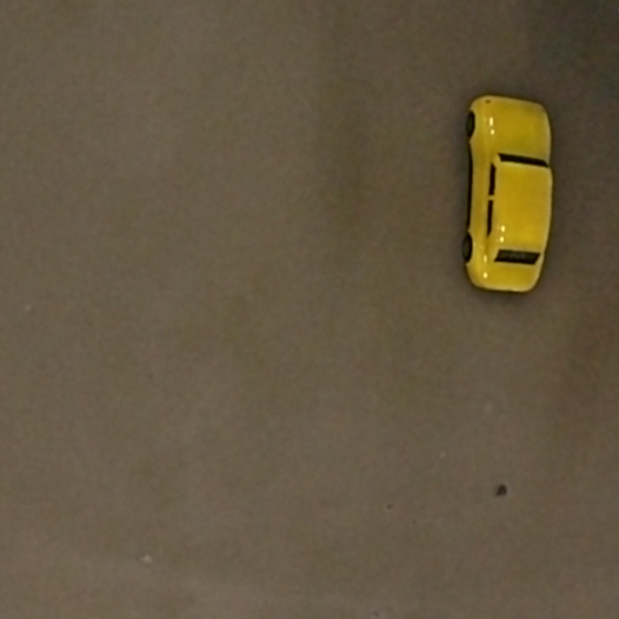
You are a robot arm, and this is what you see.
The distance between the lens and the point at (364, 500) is 309 millimetres.
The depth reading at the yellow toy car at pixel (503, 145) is 254 millimetres.
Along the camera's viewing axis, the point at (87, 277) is 284 millimetres out.
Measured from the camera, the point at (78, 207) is 278 millimetres away.
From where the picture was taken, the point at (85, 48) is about 263 millimetres away.
